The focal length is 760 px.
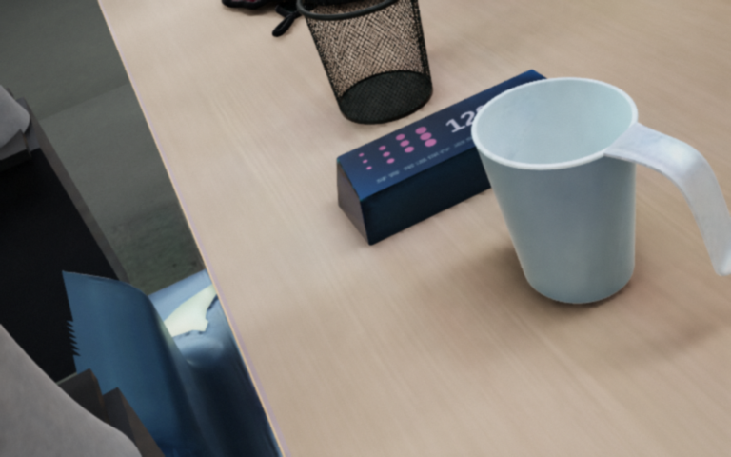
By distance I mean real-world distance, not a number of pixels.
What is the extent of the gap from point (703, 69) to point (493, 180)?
0.901 ft

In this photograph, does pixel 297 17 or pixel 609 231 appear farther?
pixel 297 17

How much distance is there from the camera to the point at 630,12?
65.0cm

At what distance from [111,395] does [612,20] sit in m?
0.496

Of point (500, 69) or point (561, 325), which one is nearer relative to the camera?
point (561, 325)

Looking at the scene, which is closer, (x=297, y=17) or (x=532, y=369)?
(x=532, y=369)

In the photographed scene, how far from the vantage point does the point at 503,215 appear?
39.6 centimetres

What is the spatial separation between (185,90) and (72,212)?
6.75 inches

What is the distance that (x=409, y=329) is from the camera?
16.78 inches

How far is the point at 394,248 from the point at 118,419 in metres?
0.193

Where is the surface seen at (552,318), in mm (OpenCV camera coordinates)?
(101, 49, 408)

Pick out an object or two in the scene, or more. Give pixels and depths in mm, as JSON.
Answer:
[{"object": "pale blue mug", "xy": [562, 223], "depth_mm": 368}, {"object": "black mesh pen holder", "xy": [383, 107], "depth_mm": 619}]

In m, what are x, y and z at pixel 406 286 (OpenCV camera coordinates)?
(0.025, 0.035, 0.454)

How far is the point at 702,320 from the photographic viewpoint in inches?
15.14

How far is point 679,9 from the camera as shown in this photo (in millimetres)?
634

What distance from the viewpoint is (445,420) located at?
1.227 ft

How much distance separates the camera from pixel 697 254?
42.0cm

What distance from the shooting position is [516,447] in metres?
0.354
